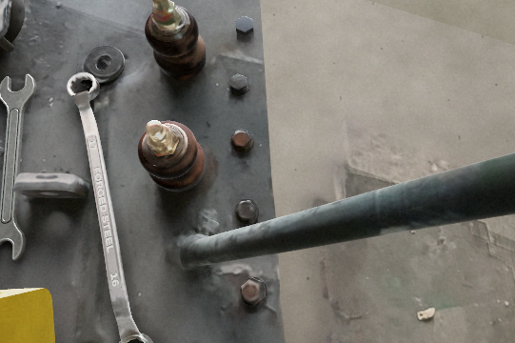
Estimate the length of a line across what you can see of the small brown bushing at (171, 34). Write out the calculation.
True size ≈ 4.6 cm
Endpoints: (149, 44), (197, 24)
Size in pixels = √((197 − 149)² + (44 − 24)²) = 52 px
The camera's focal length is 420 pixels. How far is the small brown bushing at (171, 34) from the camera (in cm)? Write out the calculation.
Depth = focal length × true size / size in pixels = 420 × 4.6 / 52 = 37.2 cm
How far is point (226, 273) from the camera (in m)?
0.362
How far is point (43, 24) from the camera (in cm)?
44.6
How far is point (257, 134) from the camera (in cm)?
40.6
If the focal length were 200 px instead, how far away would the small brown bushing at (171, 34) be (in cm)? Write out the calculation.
Depth = focal length × true size / size in pixels = 200 × 4.6 / 52 = 17.7 cm
